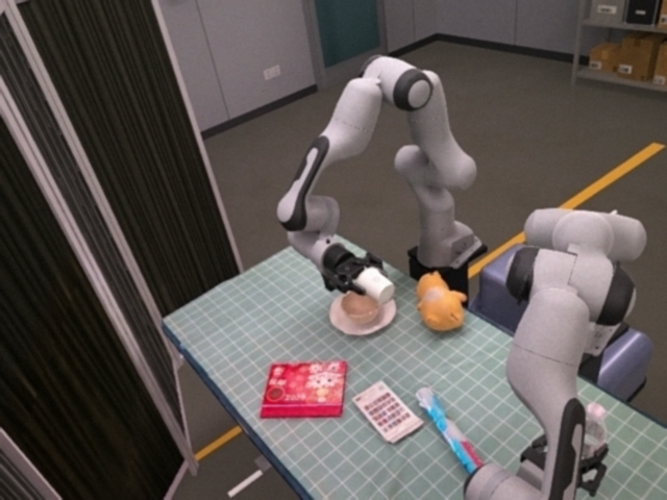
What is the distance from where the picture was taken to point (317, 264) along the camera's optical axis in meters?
1.42

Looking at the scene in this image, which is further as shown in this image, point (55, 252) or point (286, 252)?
point (286, 252)

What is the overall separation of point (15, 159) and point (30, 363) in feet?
1.70

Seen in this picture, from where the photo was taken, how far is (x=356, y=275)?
135.7 centimetres

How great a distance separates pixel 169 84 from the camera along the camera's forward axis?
2.17m

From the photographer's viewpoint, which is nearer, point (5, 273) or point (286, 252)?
point (5, 273)

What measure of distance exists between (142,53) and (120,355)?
1.14 meters

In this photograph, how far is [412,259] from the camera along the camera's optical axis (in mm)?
1834

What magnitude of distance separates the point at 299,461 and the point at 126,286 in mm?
1106

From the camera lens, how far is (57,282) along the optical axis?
145.9cm

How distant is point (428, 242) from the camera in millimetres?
1718

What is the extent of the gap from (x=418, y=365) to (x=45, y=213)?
106.7cm

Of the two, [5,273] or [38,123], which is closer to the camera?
[5,273]

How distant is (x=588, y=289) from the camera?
0.92 m

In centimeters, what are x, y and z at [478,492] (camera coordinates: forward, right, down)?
(89.7, 24.2, 40.3)

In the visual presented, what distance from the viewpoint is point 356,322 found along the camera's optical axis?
5.216 feet

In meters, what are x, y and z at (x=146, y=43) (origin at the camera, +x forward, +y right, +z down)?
(2.047, -0.711, -0.786)

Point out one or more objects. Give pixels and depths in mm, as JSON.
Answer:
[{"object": "yellow plush toy", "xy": [446, 308], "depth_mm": 1491}, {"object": "white cup", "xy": [380, 288], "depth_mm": 1269}, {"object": "red calendar", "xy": [328, 378], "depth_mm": 1456}, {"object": "white rectangular block", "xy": [392, 420], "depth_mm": 1321}]
